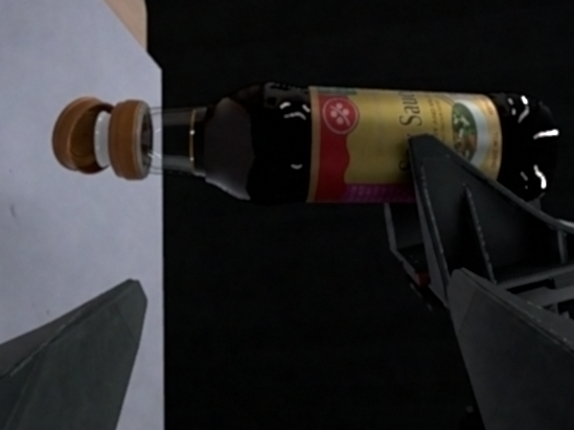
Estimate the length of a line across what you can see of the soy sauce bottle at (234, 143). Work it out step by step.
Actual size: about 25.1 cm
Opposite edges: (51, 143), (558, 143)
Apparent size = 558 - 51 = 507 px
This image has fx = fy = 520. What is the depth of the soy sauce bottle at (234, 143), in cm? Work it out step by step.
Depth = focal length * actual size / apparent size = 520 * 25.1 / 507 = 25.7 cm
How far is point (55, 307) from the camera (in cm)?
39.3
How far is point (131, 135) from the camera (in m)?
0.249
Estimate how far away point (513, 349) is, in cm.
10.8
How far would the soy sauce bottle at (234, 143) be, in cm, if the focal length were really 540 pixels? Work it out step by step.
Depth = focal length * actual size / apparent size = 540 * 25.1 / 507 = 26.7 cm
